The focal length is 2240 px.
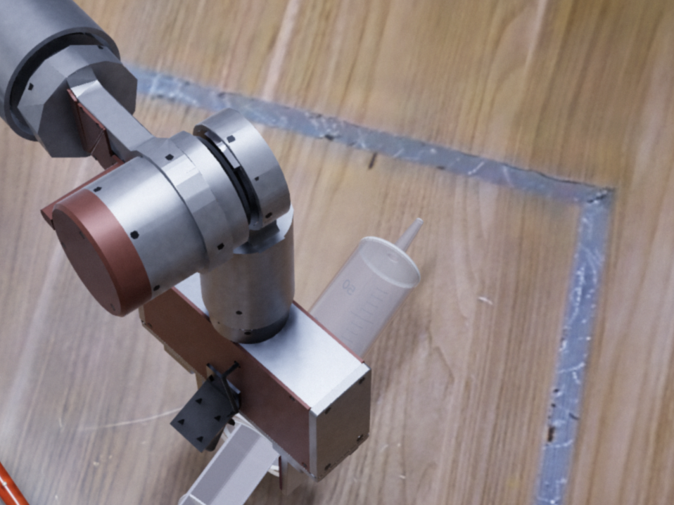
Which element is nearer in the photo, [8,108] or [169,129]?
[8,108]

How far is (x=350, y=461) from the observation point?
4.822 feet

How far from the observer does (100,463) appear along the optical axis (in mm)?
1451

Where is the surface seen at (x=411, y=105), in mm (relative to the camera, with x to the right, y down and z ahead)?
(53, -105, 1593)

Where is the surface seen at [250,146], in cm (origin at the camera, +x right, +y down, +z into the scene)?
(-4.3, -5.3, 111.7)

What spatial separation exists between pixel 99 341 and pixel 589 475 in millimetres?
337

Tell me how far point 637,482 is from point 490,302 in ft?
0.52

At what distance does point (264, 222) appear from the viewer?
3.722 ft

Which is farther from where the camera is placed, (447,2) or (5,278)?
(447,2)

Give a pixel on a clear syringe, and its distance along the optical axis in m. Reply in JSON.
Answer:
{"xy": [366, 273], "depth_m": 1.436}

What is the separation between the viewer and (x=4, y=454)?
56.94 inches

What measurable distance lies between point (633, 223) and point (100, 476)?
1.361ft

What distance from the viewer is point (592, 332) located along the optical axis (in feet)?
5.02

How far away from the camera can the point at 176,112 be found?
1570 millimetres

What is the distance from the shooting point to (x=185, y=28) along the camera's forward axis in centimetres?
160.1

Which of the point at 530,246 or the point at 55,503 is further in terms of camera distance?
the point at 530,246

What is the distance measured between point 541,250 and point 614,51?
175 mm

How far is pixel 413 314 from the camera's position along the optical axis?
1.52 meters
